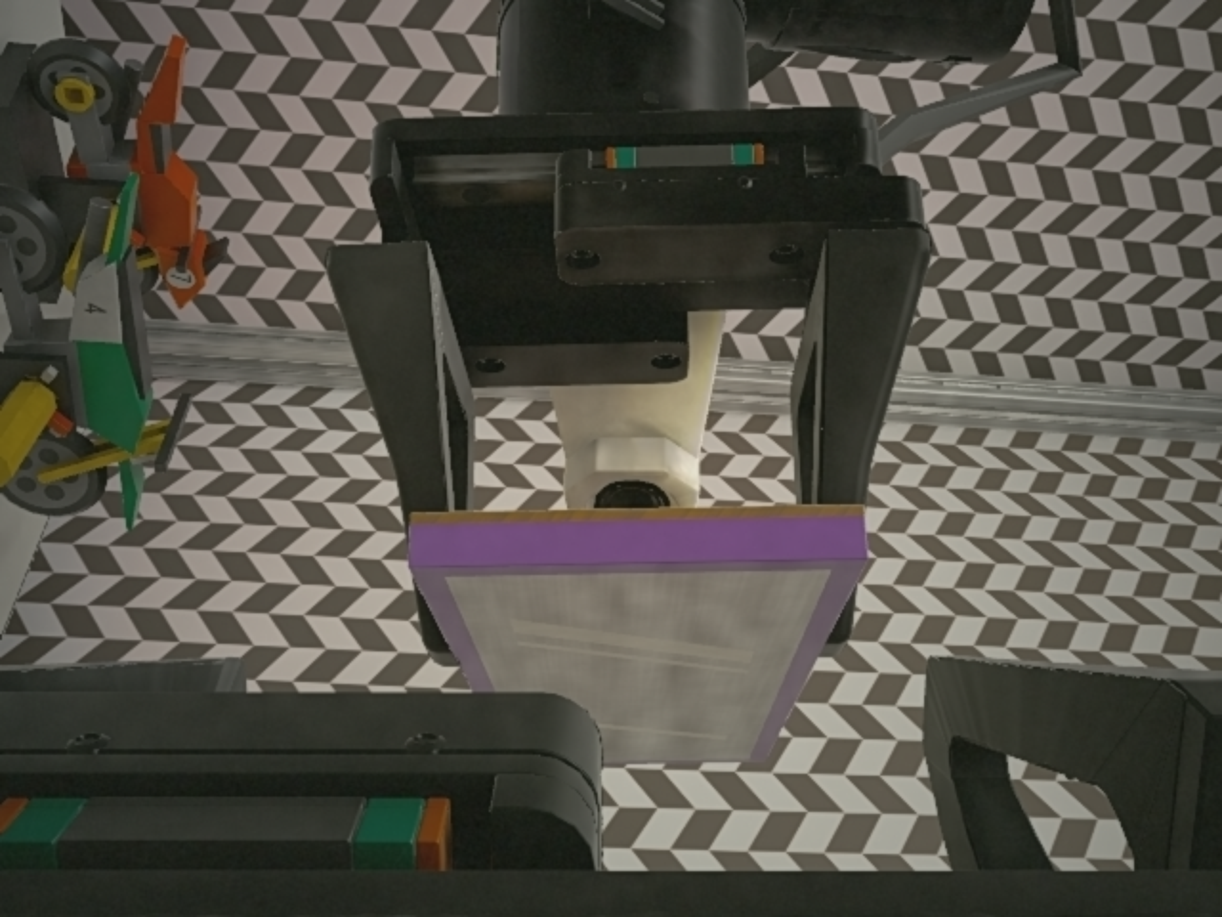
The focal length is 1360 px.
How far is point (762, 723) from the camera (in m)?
0.322
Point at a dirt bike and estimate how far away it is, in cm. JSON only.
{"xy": [98, 358], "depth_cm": 58.4}
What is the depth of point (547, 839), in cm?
8.9
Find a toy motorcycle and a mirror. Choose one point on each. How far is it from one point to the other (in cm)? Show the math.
Toy motorcycle: at (92, 109), depth ≈ 65.9 cm
Mirror: at (676, 673), depth ≈ 27.4 cm
Gap in the image plane ≈ 33.9 cm
Depth gap = 65.9 - 27.4 = 38.5 cm
Distance = √(gap in the image plane² + depth gap²) = √(33.9² + 38.5²) = 51.3 cm
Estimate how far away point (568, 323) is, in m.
0.302
